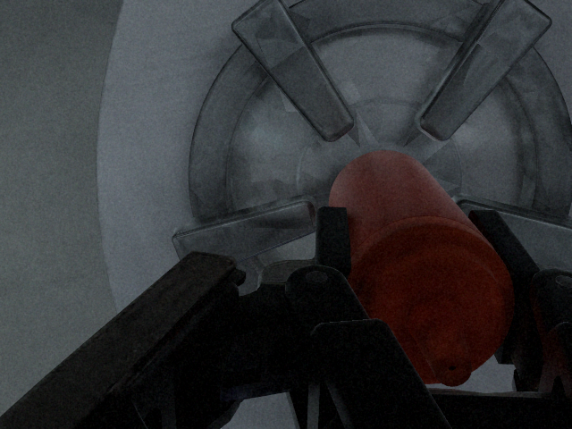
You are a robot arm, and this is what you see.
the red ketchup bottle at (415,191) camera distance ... 6.2 in.
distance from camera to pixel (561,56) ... 8.8 in.
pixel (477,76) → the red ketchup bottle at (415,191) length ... 2.5 in.
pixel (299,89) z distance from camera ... 8.0 in.
